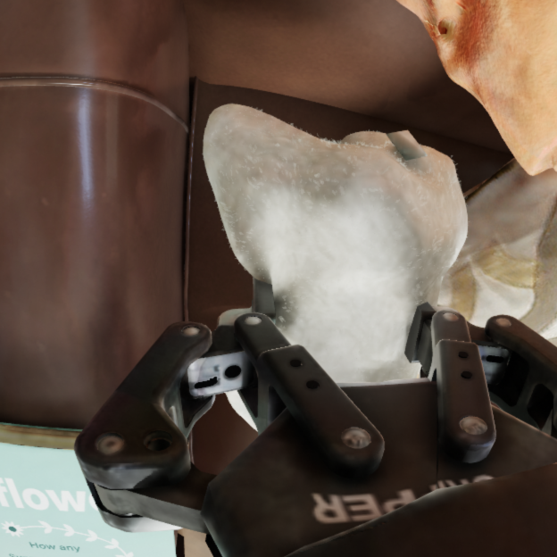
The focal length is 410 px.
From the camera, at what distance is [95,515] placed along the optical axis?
200 millimetres

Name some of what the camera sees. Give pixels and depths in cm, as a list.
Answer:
- white stuffed toy (378, 244): 12.5 cm

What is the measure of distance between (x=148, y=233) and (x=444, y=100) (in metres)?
0.265

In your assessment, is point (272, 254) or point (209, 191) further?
point (209, 191)

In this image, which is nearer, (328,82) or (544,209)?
(544,209)

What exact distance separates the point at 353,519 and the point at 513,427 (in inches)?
1.85

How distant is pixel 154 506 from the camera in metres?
0.072

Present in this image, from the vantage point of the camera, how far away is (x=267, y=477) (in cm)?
7.2

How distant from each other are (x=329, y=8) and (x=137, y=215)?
0.193m

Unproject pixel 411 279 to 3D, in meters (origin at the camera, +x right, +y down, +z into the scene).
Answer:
(0.044, 0.001, 0.131)

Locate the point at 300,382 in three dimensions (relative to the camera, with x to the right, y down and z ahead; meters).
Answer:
(0.005, 0.023, 0.089)

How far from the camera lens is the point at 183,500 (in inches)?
2.80

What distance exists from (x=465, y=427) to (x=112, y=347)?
193 millimetres

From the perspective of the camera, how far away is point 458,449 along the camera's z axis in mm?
72

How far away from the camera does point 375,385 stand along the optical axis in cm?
10.1

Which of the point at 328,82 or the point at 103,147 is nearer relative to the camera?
the point at 103,147

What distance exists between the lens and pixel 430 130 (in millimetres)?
375

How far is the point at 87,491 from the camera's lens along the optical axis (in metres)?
0.195
